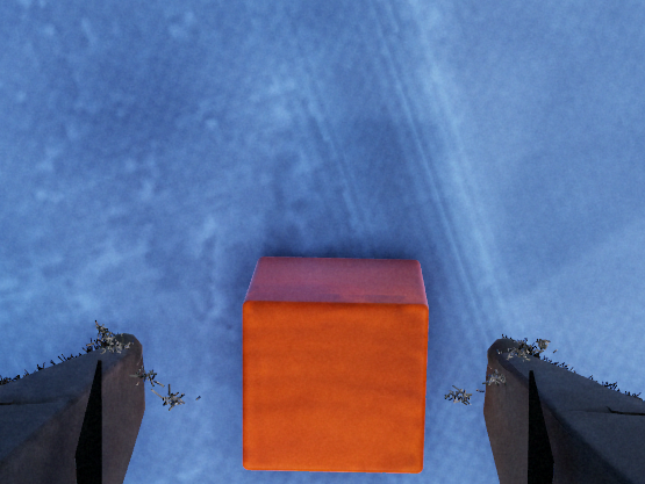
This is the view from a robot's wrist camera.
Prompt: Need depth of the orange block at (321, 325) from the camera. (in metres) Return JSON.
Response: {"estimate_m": 0.16}

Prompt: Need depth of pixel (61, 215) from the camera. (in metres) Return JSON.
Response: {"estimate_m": 0.18}

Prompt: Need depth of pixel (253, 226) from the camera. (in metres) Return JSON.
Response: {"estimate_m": 0.18}

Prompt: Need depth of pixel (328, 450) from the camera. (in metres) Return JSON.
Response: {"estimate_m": 0.16}

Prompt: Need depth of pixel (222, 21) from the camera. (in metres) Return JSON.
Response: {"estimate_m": 0.17}

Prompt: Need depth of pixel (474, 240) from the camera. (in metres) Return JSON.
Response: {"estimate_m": 0.18}

